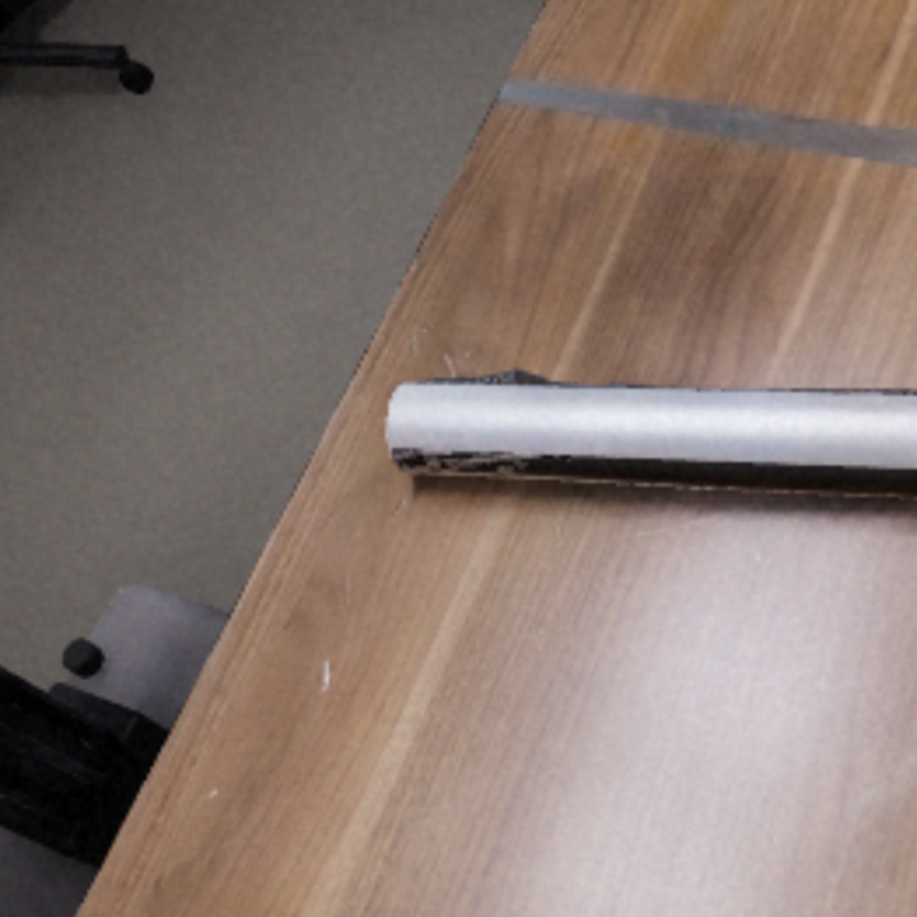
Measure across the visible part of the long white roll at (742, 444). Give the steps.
True size ≈ 4.5 cm
Edges: (740, 489), (745, 389)
Apparent size = √((745 − 740)² + (489 − 389)²) = 100 px
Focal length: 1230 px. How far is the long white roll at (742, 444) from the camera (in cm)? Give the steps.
Distance from the camera = focal length × true size ÷ apparent size = 1230 × 4.5 ÷ 100 = 55.4 cm
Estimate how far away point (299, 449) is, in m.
1.76
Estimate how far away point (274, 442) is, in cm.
177.3
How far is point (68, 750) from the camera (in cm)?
122.2
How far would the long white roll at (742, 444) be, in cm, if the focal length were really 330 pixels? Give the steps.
Distance from the camera = focal length × true size ÷ apparent size = 330 × 4.5 ÷ 100 = 14.8 cm
